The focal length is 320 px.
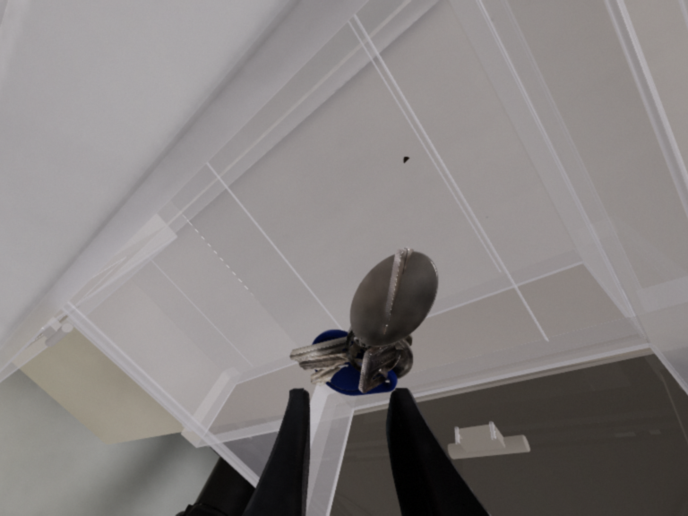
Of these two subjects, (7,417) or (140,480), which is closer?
(7,417)

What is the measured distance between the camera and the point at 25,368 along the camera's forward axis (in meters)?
0.633

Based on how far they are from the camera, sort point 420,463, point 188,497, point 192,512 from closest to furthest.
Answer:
point 420,463, point 192,512, point 188,497

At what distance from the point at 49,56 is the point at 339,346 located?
12.7 centimetres

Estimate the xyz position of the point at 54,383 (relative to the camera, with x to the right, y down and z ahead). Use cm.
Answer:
(-61.7, 26.8, 63.3)

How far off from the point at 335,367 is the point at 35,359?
785 mm

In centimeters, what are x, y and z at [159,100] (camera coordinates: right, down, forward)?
(-1.8, -1.5, 3.0)

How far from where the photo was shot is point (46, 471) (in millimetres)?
625

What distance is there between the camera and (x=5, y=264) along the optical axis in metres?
0.050

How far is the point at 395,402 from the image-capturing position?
0.097 meters

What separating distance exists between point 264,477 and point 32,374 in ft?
2.900

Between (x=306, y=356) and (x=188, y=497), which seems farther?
(x=188, y=497)

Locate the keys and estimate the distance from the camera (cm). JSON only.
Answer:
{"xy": [380, 352], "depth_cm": 12.6}

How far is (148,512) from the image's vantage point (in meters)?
0.754

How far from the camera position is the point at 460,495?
0.238 ft

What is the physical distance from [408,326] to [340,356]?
0.038 m

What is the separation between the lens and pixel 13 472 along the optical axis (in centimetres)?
58.5

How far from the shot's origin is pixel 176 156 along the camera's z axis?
3.7 cm
